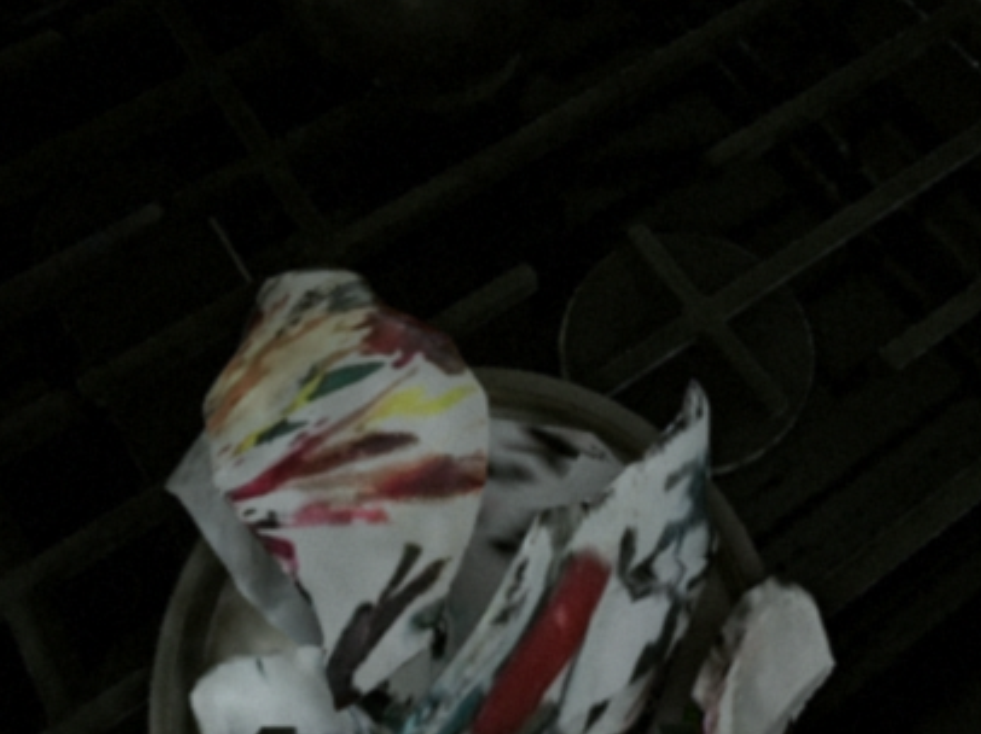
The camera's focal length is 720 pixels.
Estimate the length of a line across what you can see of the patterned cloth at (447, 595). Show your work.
True span: about 14.9 cm
Endpoints: (190, 514), (671, 666)
Span in the image = sqrt((671 - 190)^2 + (666 - 514)^2) = 504 px
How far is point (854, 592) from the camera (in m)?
0.236
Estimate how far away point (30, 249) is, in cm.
35.0
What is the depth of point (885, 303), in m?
0.340
